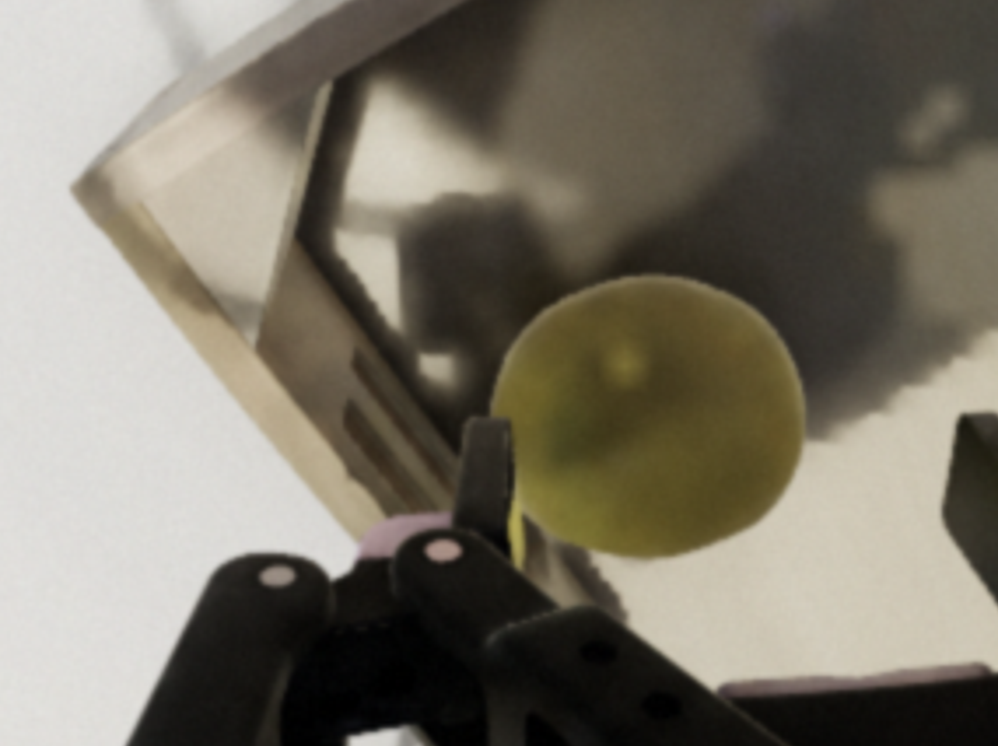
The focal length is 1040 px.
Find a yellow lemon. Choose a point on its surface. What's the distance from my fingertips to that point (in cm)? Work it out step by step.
Where the fingertips would meet: pixel (729, 444), depth ≈ 17.1 cm
Yellow lemon: pixel (695, 436), depth ≈ 17.1 cm
Forward = object depth − fingertip depth = 17.1 − 17.1 = 0.0 cm
Right of the fingertips ≈ -0.6 cm
Down from the fingertips ≈ -0.1 cm
Straight-line distance = √(forward² + right² + down²) = √(0.0² + (-0.6)² + (-0.1)²) = 0.6 cm
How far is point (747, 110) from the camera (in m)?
0.199
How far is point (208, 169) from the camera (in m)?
0.148
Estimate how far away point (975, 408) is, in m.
0.237
